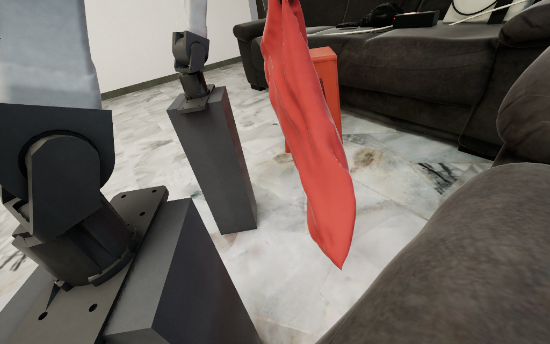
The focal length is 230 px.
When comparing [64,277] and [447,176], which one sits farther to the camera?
[447,176]

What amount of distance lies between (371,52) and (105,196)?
1565 millimetres

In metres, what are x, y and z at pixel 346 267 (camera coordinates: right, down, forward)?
(0.218, 0.292, 0.692)

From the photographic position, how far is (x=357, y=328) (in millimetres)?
213

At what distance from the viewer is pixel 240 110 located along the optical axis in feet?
6.249

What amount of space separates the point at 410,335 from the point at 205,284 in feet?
0.704

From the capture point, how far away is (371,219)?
0.822 meters

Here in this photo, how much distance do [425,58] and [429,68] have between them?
0.162 ft

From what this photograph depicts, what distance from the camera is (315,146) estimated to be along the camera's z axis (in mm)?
391

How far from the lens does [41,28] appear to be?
0.448 feet

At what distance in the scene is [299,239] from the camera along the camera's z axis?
2.615 feet

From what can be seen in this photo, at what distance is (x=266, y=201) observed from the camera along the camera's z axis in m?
0.975

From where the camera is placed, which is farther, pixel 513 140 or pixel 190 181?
pixel 190 181

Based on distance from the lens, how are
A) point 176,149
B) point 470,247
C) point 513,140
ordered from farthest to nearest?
point 176,149
point 513,140
point 470,247

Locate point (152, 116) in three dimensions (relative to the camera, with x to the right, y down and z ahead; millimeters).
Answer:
(-1151, -521, 2118)

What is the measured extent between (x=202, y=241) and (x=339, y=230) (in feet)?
0.737

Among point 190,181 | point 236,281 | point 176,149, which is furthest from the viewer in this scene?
point 176,149

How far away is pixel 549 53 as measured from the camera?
0.335 metres

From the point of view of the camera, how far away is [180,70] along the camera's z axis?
0.575 metres

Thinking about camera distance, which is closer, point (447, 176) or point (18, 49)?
point (18, 49)

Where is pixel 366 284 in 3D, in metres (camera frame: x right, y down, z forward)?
(0.260, 0.320, 0.645)

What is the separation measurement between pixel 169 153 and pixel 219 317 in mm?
1343

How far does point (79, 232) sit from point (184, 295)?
4.18 inches
